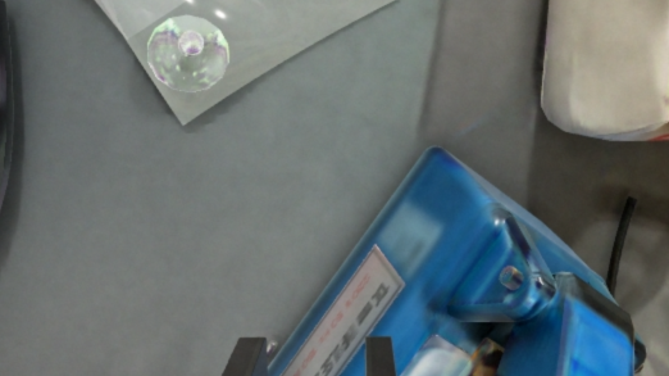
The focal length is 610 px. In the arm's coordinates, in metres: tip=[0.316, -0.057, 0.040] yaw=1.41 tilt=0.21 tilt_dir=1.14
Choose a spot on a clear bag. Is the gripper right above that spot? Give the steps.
Clear bag: at (278, 5)
Spot straight below the gripper: (282, 229)
Offset right in the image ≈ 0.000 m
Offset up in the image ≈ 0.095 m
Image right, in the arm's axes = (cos(yaw), sin(yaw)) = (cos(1.41), sin(1.41)) = (0.160, 0.987)
Image up, in the arm's axes = (-sin(yaw), cos(yaw)) = (-0.987, 0.160)
Move = offset right × image right + offset up × image up = 0.000 × (0.160, 0.987) + 0.095 × (-0.987, 0.160) = (-0.094, 0.015) m
New position = tip + move = (0.316, -0.057) + (-0.094, 0.015) = (0.222, -0.042) m
Length of the move = √((-0.094)² + 0.015²) = 0.095 m
Lined up (within 0.02 m)? 0.095 ≥ 0.02, so no
